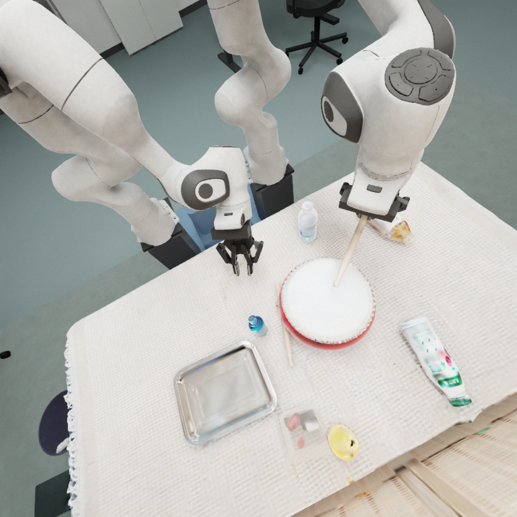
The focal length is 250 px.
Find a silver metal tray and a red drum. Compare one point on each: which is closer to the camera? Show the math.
Silver metal tray: pixel (209, 411), depth: about 65.9 cm
Red drum: pixel (314, 320), depth: about 57.9 cm
Comparison: 57.9 < 65.9
Answer: red drum
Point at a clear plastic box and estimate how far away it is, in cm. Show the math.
Pixel: (297, 431)
Edge pixels: (284, 438), (322, 428)
Size in pixels = sqrt((322 - 284)^2 + (438 - 428)^2) = 39 px
Real size: about 8.1 cm
Depth = focal length * real size / size in pixels = 250 * 8.1 / 39 = 51.9 cm
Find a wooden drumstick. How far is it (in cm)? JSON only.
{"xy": [351, 246], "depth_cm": 56.1}
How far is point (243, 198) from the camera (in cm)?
58.8
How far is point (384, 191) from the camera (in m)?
0.383
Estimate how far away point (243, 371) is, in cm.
68.5
